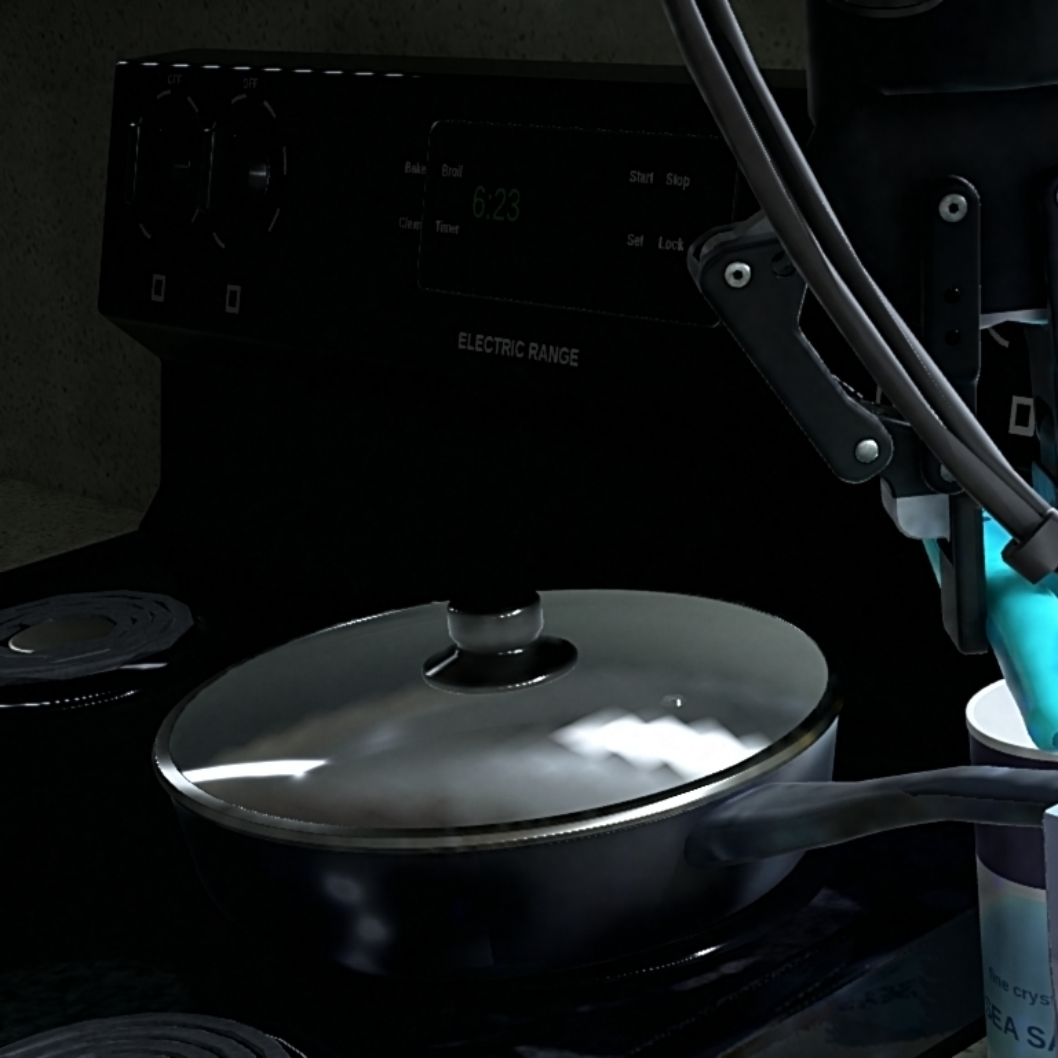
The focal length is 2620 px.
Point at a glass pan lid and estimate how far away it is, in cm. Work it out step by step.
Pixel: (269, 748)
Edges: (153, 763), (845, 670)
Apparent size = sqrt((845 - 153)^2 + (763 - 670)^2) = 698 px
Physical size ≈ 26.9 cm
Distance from the camera = focal length * physical size / apparent size = 2620 * 26.9 / 698 = 101.0 cm
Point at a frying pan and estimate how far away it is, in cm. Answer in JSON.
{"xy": [558, 893], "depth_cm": 92.4}
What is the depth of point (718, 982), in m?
0.970
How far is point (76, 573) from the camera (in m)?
1.539
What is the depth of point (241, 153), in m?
1.435
